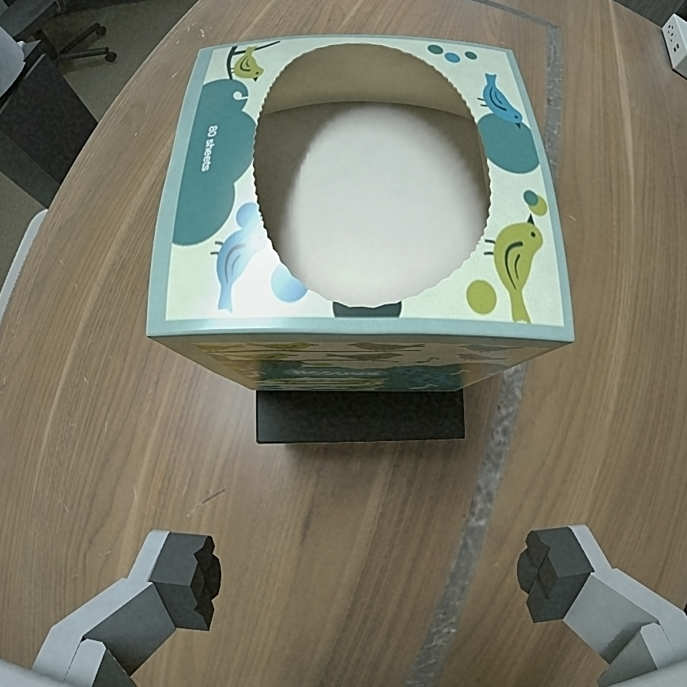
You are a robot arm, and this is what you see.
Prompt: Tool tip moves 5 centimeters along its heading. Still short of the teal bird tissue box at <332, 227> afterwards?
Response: yep

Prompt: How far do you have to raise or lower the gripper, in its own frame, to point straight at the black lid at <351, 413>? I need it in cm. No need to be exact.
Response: down: 3 centimeters

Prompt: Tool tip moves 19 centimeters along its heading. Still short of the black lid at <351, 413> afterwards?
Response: nope

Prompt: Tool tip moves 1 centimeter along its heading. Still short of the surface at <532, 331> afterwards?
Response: yep

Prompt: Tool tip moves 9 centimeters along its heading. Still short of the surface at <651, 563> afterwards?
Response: yep

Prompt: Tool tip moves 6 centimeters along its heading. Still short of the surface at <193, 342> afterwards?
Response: nope

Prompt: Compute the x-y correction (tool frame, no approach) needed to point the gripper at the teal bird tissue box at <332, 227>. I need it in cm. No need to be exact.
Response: left: 1 centimeter / up: 7 centimeters

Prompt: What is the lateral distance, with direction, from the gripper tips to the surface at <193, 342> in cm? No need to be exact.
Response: left: 5 centimeters

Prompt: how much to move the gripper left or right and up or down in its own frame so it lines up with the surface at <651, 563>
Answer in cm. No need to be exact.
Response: right: 27 centimeters, down: 19 centimeters

